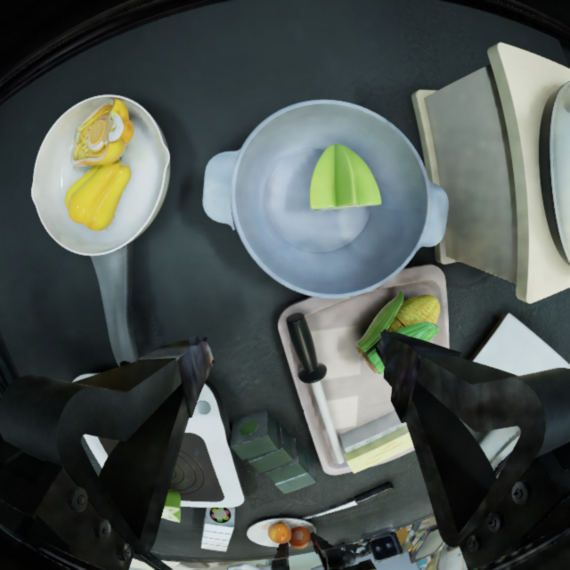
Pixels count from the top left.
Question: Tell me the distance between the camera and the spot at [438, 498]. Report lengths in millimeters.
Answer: I'd estimate 61mm.

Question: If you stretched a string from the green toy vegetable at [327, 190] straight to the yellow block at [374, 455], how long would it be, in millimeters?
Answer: Looks like 244mm.

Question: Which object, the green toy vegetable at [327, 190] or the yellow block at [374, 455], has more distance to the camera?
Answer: The farther one is the yellow block.

